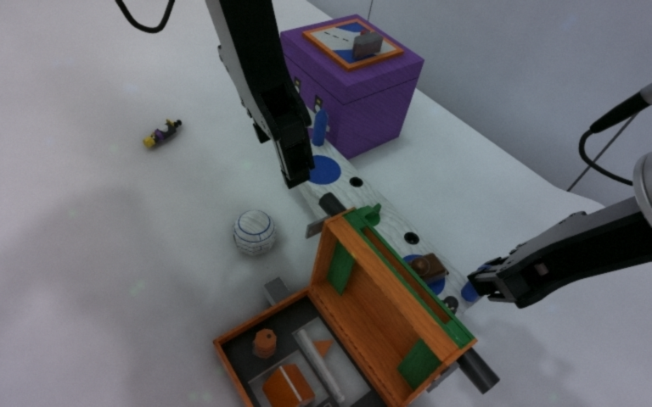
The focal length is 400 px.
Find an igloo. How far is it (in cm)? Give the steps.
Pixel: (253, 229)
Opposite edges: (248, 211), (261, 253)
Apparent size = √((261 - 248)² + (253 - 211)²) = 44 px
Real size ≈ 4.2 cm
Distance from the camera = focal length × real size / apparent size = 400 × 4.2 / 44 = 38.2 cm
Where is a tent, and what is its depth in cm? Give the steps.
Pixel: (289, 381)
Opposite edges: (269, 401), (304, 378)
Apparent size = √((304 - 269)² + (401 - 378)²) = 42 px
Real size ≈ 2.9 cm
Distance from the camera = focal length × real size / apparent size = 400 × 2.9 / 42 = 27.6 cm
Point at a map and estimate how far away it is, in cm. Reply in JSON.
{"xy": [338, 45], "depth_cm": 42.4}
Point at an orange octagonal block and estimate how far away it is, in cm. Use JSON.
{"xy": [267, 342], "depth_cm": 30.1}
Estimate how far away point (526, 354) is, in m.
0.348
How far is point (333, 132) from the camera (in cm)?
43.5
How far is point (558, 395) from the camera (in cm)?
32.7
